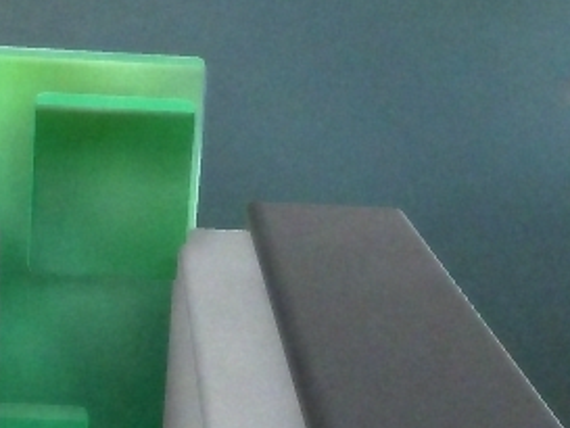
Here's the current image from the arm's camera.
How far back from the lens is the spot at pixel (x=117, y=76) in centimetres? Tell me briefly.
Answer:
Its depth is about 5.8cm.
Find the distance between the spot at pixel (x=90, y=159) and the spot at pixel (x=472, y=385). Report lengths in centimetres. Tell me briefly.
Answer:
Estimated: 1.9cm.
depth from camera for the spot at pixel (x=155, y=295)
Report lengths in centimetres. Tell me briefly.
Answer:
It's about 6.1cm away.
I'd like the distance from the camera to the spot at pixel (x=90, y=159). Report lengths in centimetres. Tell me briefly.
Answer:
Approximately 5.7cm.
How far from the camera would you say the spot at pixel (x=191, y=291) is in centimetres? Tell me briefly.
Answer:
Roughly 5.4cm from the viewpoint.
Please report the distance between the lens and the spot at pixel (x=59, y=159). Report lengths in centimetres. Tell me briefly.
Answer:
5.7cm, roughly.
Depth to the spot at pixel (x=46, y=418), please. Report lengths in centimetres. Tell me briefly.
Answer:
Estimated at 6.1cm.
If I'm looking through this camera, how far away is the spot at pixel (x=472, y=385) in centimetres? Tell me briefly.
Answer:
I'd say 4.6cm.
